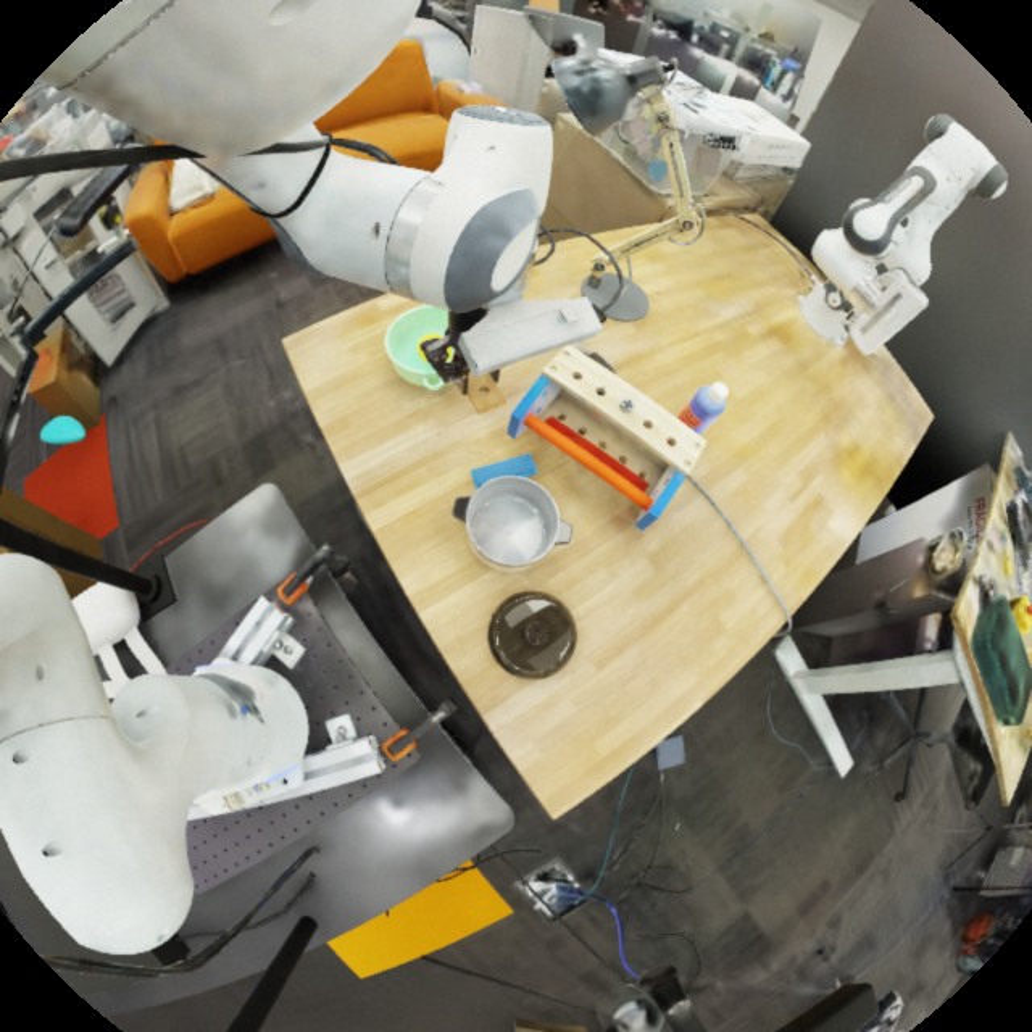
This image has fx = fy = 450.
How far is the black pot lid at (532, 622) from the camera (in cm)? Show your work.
True size ≈ 12.2 cm
Edge pixels: (532, 590), (532, 680)
Apparent size = 680 - 590 = 90 px
Depth = focal length * true size / apparent size = 450 * 12.2 / 90 = 61.0 cm
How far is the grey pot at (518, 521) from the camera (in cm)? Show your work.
True size ≈ 12.9 cm
Edge pixels: (470, 544), (553, 498)
Apparent size = sqrt((553 - 470)^2 + (544 - 498)^2) = 95 px
Depth = focal length * true size / apparent size = 450 * 12.9 / 95 = 61.1 cm
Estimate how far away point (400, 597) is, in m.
1.325
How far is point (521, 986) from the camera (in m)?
0.901
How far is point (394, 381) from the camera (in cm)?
70.2
